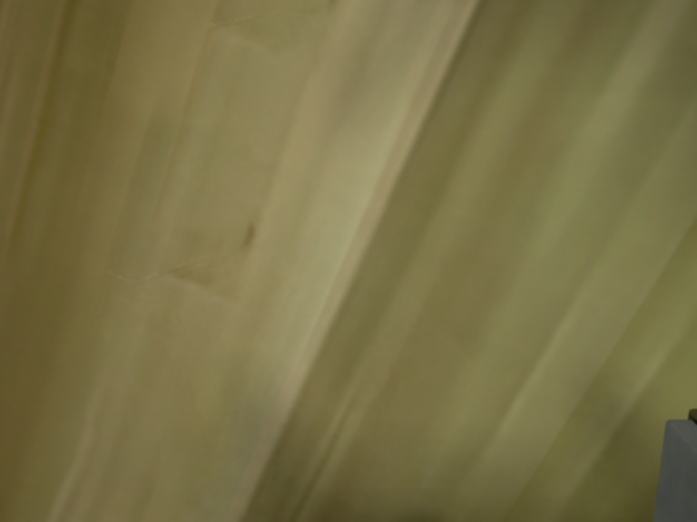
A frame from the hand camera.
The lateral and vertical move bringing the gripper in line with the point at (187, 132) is 41 millimeters left and 32 millimeters up.
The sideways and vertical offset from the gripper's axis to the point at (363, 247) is 8 millimeters right and 2 millimeters up.
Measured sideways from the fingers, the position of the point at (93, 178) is 70 millimeters left.
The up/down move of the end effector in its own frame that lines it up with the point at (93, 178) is 18 millimeters up.
